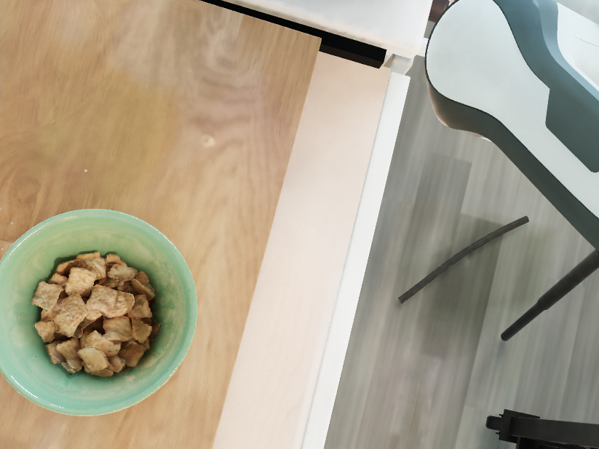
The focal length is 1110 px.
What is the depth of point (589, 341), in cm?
193.8
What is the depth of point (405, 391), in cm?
186.9
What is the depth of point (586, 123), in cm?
59.0
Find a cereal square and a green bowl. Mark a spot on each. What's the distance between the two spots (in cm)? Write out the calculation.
Cereal square: pixel (70, 318), depth ≈ 87.7 cm
Green bowl: pixel (44, 239), depth ≈ 84.8 cm
Gap across the image ≈ 6.5 cm
Depth gap = 87.7 - 84.8 = 2.9 cm
Distance = √(gap across the image² + depth gap²) = √(6.5² + 2.9²) = 7.1 cm
